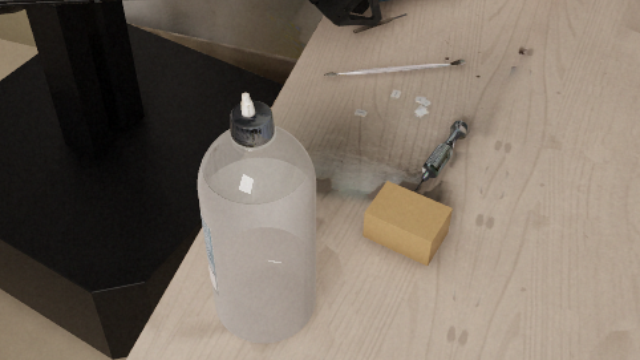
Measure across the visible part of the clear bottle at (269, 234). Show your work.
Physical size ≈ 8.4 cm
Edges: (204, 234), (316, 234)
Apparent size = 316 − 204 = 112 px
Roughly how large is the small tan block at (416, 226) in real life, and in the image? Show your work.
Physical size ≈ 7.4 cm
Edges: (369, 204), (443, 239)
Apparent size = √((443 − 369)² + (239 − 204)²) = 82 px
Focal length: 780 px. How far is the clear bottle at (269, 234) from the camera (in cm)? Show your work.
Depth = focal length × physical size / apparent size = 780 × 8.4 / 112 = 58.5 cm
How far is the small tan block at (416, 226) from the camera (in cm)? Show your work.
Depth = focal length × physical size / apparent size = 780 × 7.4 / 82 = 70.4 cm
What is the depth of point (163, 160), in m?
1.494
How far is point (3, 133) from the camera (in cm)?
155.7
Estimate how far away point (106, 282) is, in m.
1.289
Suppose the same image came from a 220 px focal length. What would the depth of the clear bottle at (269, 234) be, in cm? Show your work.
Depth = focal length × physical size / apparent size = 220 × 8.4 / 112 = 16.5 cm
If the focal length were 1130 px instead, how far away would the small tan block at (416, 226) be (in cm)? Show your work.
Depth = focal length × physical size / apparent size = 1130 × 7.4 / 82 = 102.0 cm
